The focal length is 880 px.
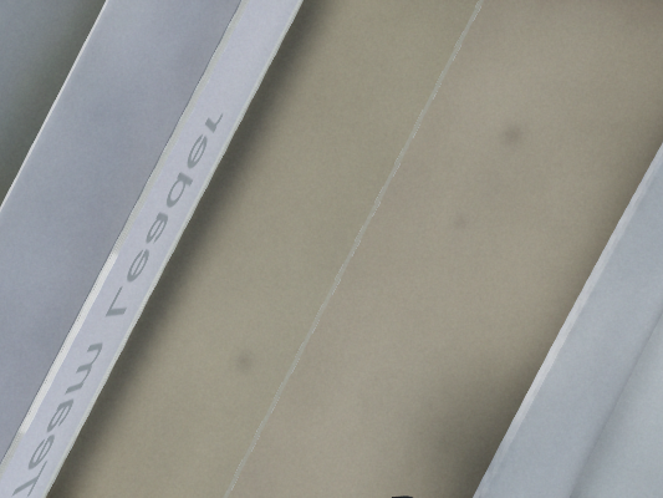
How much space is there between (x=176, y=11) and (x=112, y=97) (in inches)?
1.17

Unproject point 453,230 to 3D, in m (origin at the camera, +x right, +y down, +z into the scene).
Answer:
(0.031, -0.005, 0.221)

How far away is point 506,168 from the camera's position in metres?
0.219

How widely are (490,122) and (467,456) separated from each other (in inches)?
3.26

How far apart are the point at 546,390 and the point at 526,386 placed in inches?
2.00

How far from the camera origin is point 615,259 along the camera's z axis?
6.07 inches

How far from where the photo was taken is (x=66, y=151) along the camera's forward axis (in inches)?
8.88

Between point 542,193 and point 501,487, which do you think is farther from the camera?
point 542,193

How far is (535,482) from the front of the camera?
6.74 inches

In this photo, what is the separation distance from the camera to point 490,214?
0.715 feet

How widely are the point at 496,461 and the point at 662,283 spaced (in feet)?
0.202

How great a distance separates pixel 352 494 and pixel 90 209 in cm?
10.4

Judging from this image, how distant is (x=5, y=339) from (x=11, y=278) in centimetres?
1.8

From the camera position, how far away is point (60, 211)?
23.2 centimetres

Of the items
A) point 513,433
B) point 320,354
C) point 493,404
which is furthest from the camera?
point 320,354

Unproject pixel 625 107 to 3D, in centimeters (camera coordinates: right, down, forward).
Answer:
(7.0, -3.4, 21.0)

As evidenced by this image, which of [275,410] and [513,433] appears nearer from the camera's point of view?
[513,433]

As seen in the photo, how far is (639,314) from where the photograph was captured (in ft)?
0.598

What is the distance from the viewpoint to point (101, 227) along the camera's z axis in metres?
0.247

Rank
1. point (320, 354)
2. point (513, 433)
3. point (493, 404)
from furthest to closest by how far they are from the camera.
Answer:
point (320, 354), point (493, 404), point (513, 433)

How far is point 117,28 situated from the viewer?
8.79 inches

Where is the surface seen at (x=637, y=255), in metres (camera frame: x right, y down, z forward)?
(0.057, 0.001, 0.164)
